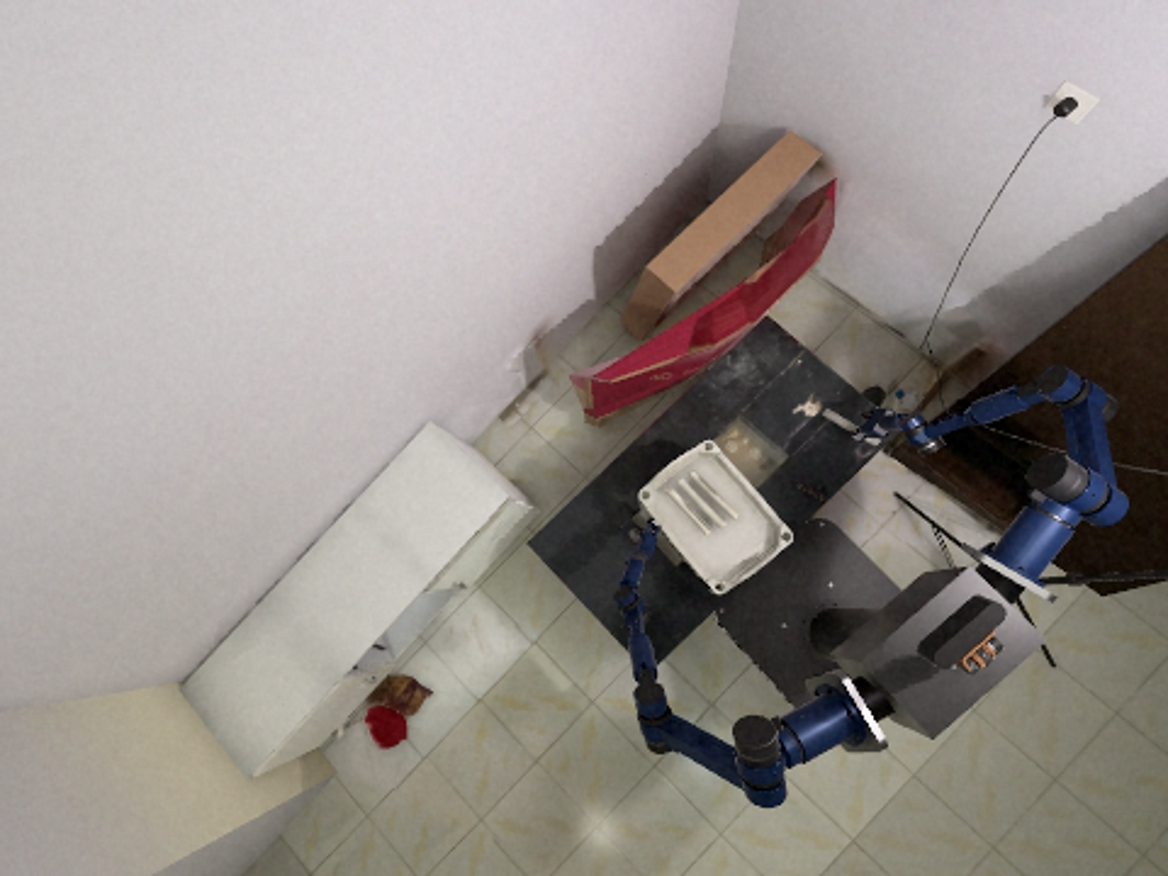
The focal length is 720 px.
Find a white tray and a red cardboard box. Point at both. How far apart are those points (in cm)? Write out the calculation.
White tray: pixel (733, 546), depth ≈ 216.2 cm
Red cardboard box: pixel (716, 324), depth ≈ 224.1 cm
Offset across the image ≈ 67.8 cm
Depth offset = 224.1 - 216.2 = 7.9 cm
Straight-line distance = sqrt(offset across the image^2 + depth offset^2) = sqrt(67.8^2 + 7.9^2) = 68.3 cm
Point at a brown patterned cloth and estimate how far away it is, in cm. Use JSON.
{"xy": [388, 692], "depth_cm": 277.3}
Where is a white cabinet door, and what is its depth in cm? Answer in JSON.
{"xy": [366, 682], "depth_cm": 248.0}
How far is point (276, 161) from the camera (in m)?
1.218
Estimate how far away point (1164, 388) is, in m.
1.753
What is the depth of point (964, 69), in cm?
169.1
